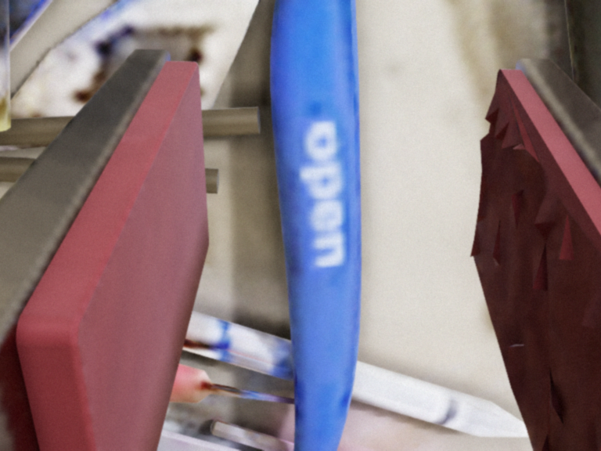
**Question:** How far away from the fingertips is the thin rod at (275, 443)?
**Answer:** 9.0 cm

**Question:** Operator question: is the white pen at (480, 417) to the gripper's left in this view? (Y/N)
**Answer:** N

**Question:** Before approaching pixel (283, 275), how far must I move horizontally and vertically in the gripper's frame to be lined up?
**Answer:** left 0.9 cm and down 4.2 cm

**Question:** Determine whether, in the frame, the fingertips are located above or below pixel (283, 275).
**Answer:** above

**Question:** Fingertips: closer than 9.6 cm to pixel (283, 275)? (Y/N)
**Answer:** Y

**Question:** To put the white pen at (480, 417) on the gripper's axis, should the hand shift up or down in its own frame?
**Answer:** down

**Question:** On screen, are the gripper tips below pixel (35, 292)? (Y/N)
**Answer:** N

